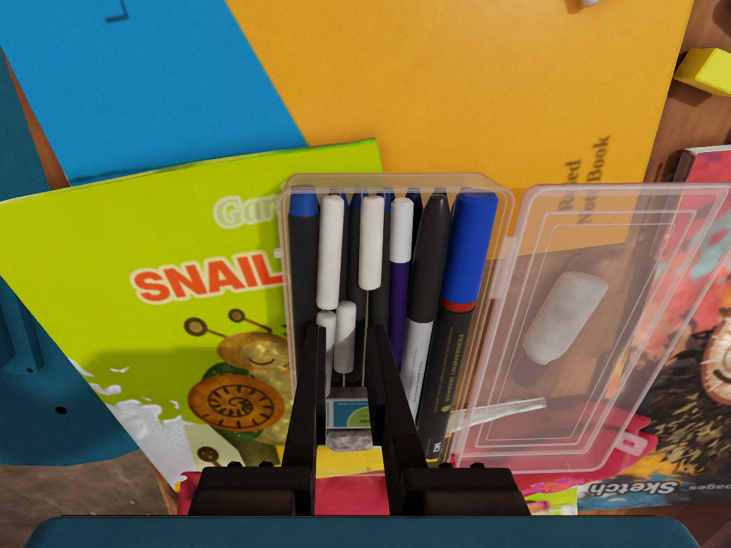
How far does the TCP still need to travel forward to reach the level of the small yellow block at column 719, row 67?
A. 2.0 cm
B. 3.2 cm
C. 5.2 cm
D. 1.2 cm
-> B
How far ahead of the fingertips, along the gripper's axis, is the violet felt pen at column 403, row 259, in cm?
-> 0.9 cm
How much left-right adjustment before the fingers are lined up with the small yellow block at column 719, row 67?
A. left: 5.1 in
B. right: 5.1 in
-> B
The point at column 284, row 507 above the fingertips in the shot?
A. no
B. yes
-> A
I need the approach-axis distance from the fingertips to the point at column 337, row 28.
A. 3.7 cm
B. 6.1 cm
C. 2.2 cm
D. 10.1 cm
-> A
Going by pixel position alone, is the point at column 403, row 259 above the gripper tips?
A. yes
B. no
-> A
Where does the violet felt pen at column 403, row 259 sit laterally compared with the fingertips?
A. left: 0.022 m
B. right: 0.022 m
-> B
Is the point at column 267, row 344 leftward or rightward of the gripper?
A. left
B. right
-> A
